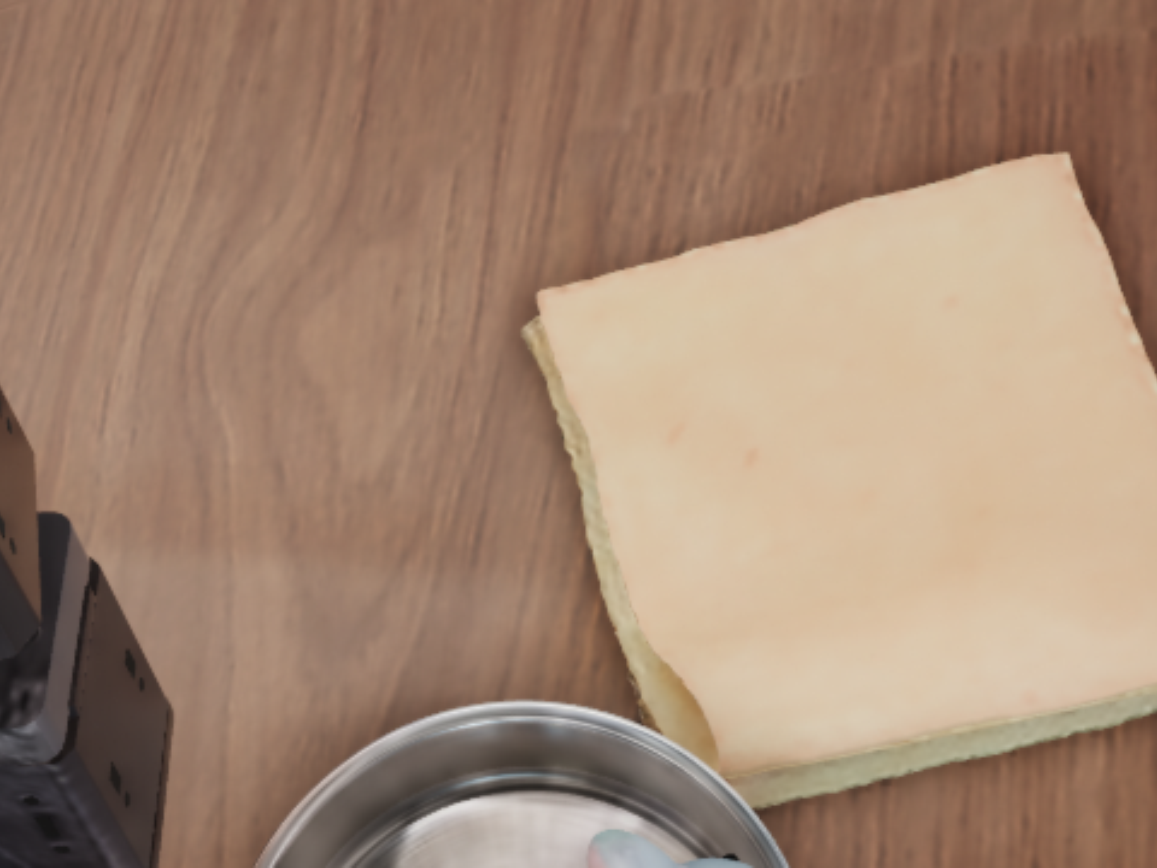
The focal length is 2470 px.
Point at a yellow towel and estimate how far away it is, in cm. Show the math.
Position in the image: (789, 616)
Opposite edges: (810, 217), (964, 759)
Size in pixels = √((964 - 810)² + (759 - 217)²) = 563 px
True size ≈ 10.6 cm
Distance from the camera = focal length × true size / size in pixels = 2470 × 10.6 / 563 = 46.5 cm
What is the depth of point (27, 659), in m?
0.274
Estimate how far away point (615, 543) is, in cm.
44.5
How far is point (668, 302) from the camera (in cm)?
46.2
